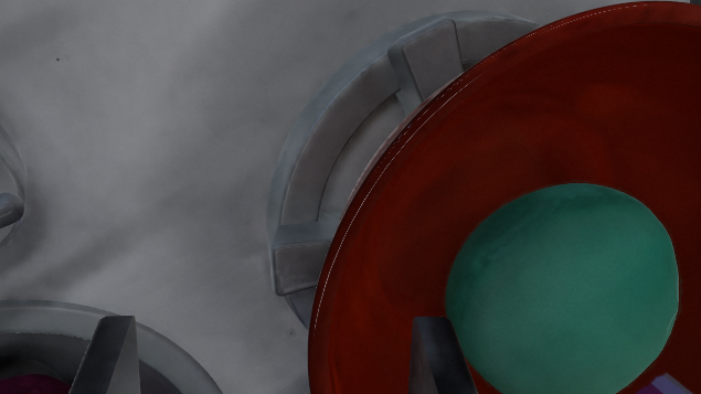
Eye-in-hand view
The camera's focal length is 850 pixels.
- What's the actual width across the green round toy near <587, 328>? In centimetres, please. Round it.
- 7 cm
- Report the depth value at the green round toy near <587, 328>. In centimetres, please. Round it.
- 22 cm
